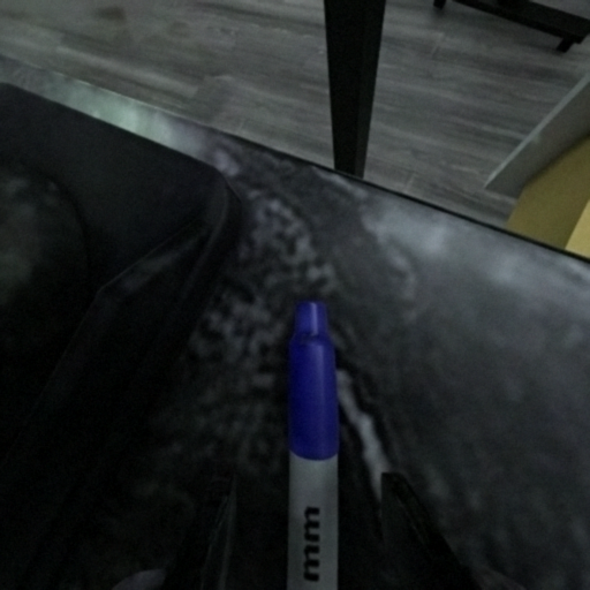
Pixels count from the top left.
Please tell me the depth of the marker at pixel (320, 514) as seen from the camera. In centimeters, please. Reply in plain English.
Seen from the camera, the marker at pixel (320, 514) lies at a depth of 8.5 cm.

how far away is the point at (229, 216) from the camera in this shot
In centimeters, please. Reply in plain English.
In camera coordinates, the point at (229, 216) has a depth of 11.4 cm.

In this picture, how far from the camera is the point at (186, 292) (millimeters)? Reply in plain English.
The range from the camera to the point at (186, 292) is 110 mm.

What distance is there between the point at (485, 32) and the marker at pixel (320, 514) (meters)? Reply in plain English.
A straight line from the point at (485, 32) to the marker at pixel (320, 514) would be 1.707 m long.

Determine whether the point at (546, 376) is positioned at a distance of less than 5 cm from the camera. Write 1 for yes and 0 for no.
0

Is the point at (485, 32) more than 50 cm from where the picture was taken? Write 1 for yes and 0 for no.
1

